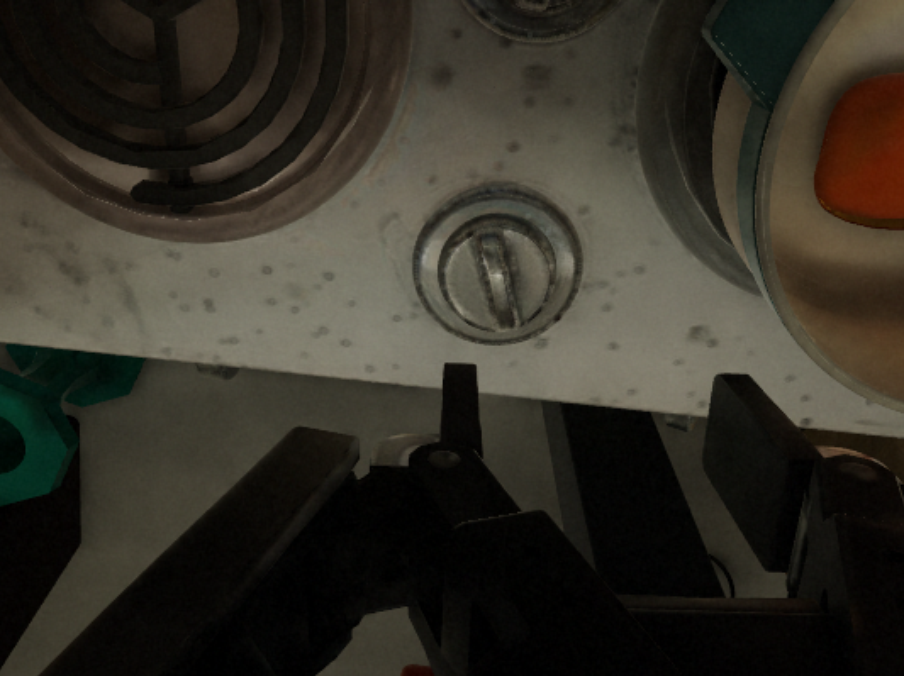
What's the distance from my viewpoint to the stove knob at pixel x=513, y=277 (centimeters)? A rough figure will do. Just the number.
26
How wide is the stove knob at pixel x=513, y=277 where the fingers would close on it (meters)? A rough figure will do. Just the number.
0.04
